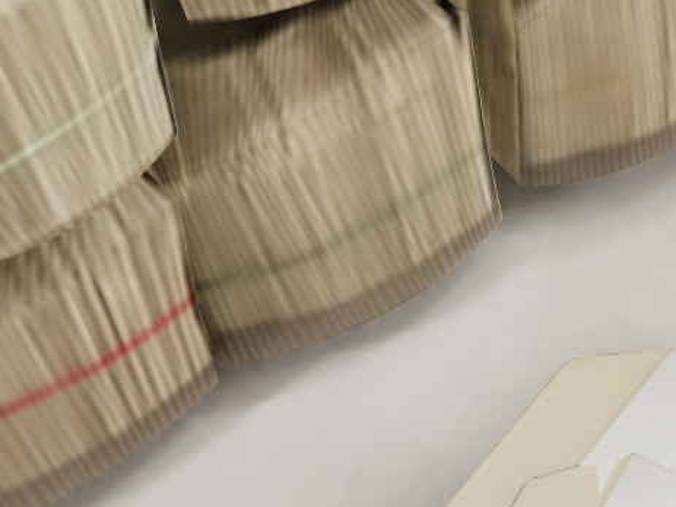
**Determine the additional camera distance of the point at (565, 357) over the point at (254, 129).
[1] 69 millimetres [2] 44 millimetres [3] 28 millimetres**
[1] 69 millimetres

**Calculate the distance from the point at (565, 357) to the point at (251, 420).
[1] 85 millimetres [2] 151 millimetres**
[1] 85 millimetres

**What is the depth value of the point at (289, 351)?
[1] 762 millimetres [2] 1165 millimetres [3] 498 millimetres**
[3] 498 millimetres

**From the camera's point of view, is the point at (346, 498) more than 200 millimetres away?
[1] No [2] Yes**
[2] Yes

